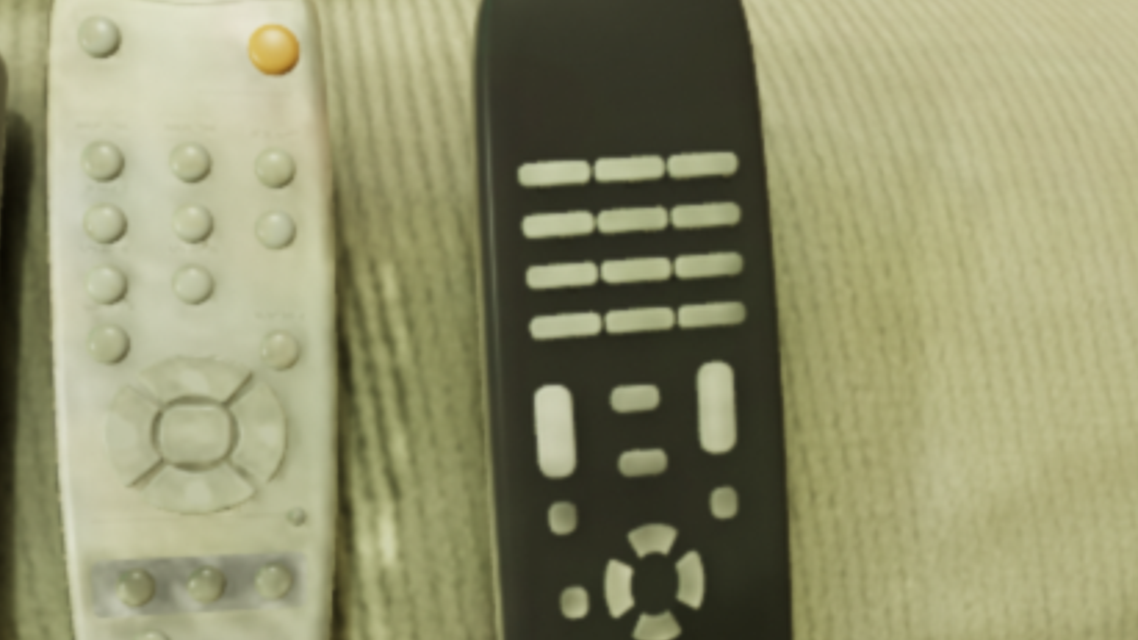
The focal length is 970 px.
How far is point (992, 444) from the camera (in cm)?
22.3
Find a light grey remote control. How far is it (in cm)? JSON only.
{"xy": [231, 428], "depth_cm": 16.4}
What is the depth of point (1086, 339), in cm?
22.3
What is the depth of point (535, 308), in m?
0.165
